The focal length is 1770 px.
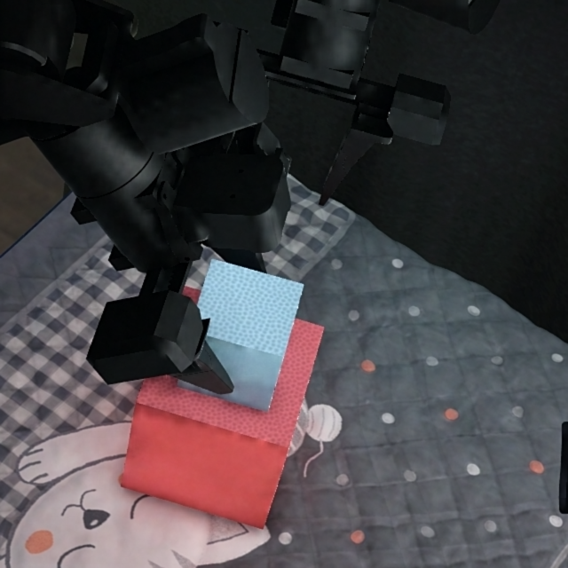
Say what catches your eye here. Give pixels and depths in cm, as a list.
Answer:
- red cube (212, 473): 113.4 cm

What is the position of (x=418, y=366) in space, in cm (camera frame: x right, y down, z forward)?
(9.7, 6.0, 127.7)

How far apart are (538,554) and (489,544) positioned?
1.33 inches

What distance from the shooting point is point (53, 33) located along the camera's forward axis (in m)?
0.925

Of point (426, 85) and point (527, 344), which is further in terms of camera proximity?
point (527, 344)

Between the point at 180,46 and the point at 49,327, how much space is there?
1.220 ft

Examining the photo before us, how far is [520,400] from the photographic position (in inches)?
50.11

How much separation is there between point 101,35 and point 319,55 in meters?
0.261

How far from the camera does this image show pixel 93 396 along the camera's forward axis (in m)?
1.214

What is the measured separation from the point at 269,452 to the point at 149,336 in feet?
0.527

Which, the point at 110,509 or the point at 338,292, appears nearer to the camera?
the point at 110,509

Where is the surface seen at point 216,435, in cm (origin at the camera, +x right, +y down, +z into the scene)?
(-4.2, 9.4, 110.0)

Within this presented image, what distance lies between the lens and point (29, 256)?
128.0cm

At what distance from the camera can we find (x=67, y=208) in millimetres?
1312

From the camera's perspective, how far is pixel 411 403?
125.6 cm

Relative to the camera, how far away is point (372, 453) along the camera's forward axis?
1.224 meters

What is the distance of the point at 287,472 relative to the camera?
120.2cm

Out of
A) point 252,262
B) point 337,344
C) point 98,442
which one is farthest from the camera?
point 337,344
